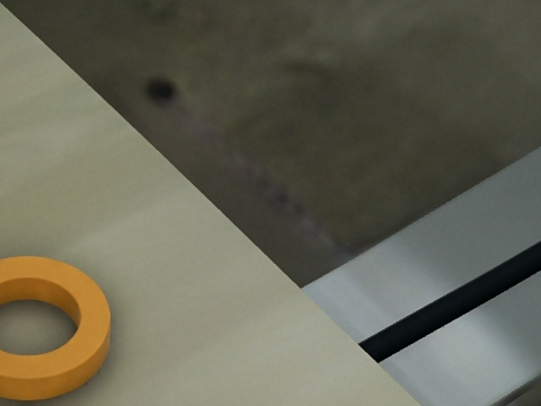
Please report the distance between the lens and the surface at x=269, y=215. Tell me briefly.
The depth is 1.79 m.
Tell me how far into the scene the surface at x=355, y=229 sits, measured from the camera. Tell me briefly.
About 1.79 m.
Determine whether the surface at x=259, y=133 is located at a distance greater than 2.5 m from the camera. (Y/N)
N.
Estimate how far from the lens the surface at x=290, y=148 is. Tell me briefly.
That's 1.84 m.
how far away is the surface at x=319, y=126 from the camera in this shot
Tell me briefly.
Its depth is about 1.85 m.
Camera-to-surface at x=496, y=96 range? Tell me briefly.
Estimated at 1.89 m.
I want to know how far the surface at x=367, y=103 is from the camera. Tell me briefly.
Somewhere near 1.87 m.
